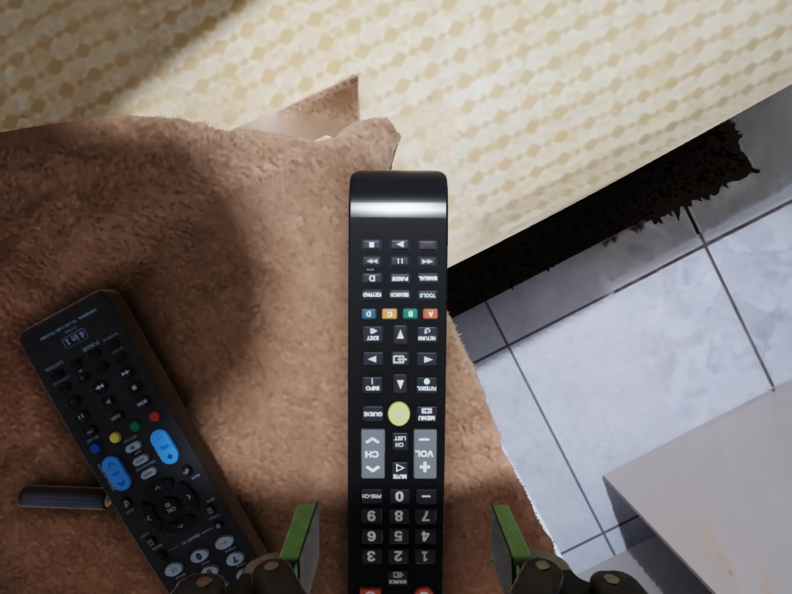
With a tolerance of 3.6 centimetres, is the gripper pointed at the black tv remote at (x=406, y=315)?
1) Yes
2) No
2

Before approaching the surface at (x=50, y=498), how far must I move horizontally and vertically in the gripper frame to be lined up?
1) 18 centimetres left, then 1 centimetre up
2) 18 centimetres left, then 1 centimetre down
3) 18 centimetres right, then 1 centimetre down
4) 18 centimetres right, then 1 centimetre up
2

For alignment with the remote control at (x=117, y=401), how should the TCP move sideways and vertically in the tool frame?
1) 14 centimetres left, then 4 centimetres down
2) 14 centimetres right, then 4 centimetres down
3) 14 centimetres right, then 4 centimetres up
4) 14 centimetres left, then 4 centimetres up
4

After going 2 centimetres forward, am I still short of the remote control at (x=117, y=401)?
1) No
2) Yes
2

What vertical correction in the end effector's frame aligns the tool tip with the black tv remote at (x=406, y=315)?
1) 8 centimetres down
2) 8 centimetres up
2

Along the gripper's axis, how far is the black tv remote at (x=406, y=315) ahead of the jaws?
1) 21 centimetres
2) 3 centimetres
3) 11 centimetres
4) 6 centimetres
2

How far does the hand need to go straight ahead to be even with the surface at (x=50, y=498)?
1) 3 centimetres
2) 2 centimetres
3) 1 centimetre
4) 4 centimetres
4

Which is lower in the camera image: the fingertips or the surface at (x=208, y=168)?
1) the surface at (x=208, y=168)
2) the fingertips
2

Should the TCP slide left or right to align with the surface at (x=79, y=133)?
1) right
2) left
2

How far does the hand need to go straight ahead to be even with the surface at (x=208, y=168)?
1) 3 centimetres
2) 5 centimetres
2

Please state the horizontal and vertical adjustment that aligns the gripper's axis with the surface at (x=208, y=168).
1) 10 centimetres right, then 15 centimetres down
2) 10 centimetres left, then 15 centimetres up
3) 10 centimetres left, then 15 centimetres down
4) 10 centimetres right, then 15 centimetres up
2

